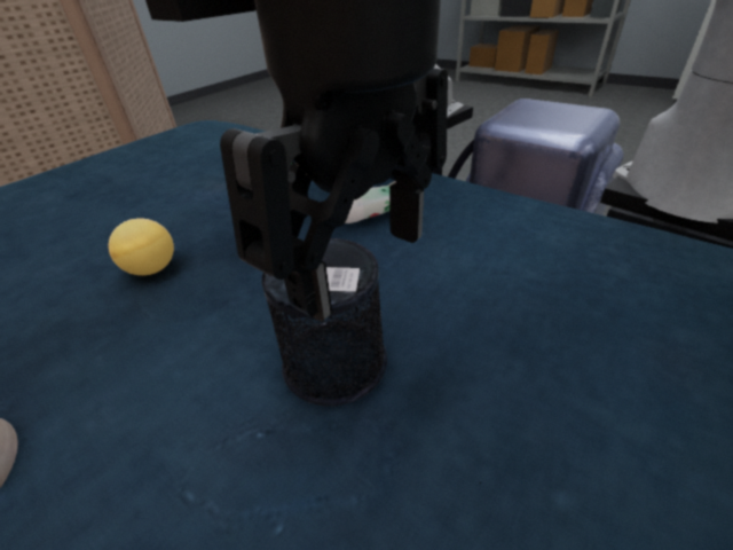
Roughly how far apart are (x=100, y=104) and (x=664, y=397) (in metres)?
1.325

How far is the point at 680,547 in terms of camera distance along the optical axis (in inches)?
8.86

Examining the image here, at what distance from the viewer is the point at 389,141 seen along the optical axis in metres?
0.201

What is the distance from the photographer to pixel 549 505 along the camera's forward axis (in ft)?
0.805

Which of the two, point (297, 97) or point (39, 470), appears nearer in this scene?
point (297, 97)

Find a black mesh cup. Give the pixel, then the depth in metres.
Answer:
[340, 257], 0.291 metres

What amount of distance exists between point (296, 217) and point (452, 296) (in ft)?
0.796

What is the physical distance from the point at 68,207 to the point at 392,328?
548mm

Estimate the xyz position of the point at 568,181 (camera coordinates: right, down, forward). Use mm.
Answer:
(335, -155, 657)

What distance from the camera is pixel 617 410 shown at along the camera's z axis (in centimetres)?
29.2

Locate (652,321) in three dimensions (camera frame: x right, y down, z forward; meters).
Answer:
(0.258, 0.042, 0.358)

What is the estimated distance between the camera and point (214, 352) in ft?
1.175

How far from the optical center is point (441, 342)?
353 millimetres

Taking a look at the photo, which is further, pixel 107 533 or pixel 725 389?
pixel 725 389

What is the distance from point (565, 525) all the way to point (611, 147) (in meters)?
0.712

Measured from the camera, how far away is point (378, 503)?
9.91 inches

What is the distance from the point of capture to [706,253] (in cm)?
42.9

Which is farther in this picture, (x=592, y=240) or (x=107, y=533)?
(x=592, y=240)
